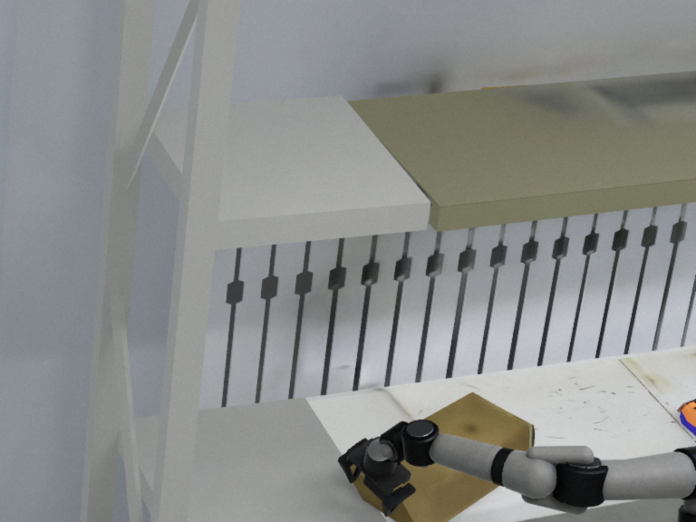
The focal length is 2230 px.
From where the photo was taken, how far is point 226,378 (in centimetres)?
425.9

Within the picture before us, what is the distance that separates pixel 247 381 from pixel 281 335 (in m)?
0.112

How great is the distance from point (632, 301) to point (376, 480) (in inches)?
36.68

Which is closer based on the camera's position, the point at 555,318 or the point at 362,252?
the point at 362,252

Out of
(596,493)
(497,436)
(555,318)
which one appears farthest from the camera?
(555,318)

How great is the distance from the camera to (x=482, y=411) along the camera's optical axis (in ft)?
13.999

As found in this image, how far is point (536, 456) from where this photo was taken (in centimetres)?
366.1

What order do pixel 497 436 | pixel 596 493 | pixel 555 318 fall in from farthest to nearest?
pixel 555 318 → pixel 497 436 → pixel 596 493

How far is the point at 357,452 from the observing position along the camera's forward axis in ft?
12.896

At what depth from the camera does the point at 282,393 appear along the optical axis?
14.178 ft

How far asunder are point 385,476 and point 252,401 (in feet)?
1.580

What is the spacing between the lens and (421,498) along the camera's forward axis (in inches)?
157.93

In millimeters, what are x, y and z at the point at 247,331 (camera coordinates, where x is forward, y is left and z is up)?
(4209, 189, -132)

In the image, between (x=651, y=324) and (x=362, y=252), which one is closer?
(x=362, y=252)

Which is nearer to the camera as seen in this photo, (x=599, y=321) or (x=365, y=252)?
(x=365, y=252)

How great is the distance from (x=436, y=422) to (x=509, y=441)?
5.64 inches

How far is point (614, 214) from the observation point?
4461 millimetres

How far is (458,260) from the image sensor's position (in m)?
4.345

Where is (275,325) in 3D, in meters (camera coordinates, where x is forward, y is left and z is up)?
(4.231, 0.138, -0.123)

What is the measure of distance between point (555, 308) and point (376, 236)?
0.478 metres

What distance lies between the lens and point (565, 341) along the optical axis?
457.6cm

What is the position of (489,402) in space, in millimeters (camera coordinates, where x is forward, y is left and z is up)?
(4298, -273, -273)

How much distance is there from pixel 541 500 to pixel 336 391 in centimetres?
79.0
